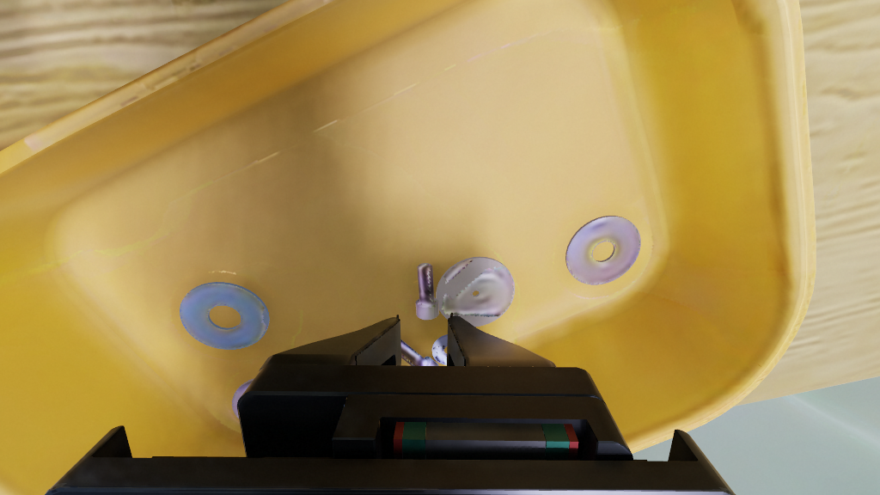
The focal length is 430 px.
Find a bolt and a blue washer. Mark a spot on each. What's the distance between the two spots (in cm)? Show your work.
Bolt: pixel (430, 304), depth: about 17.4 cm
Blue washer: pixel (255, 318), depth: about 17.4 cm
Difference in the image plane: about 7.1 cm
Depth difference = 17.4 - 17.4 = 0.0 cm
Total distance = sqrt(difference in the image plane^2 + depth difference^2) = sqrt(7.1^2 + 0.0^2) = 7.1 cm
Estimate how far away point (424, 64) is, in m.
0.142
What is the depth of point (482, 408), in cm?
7.3
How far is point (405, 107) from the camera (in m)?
0.147
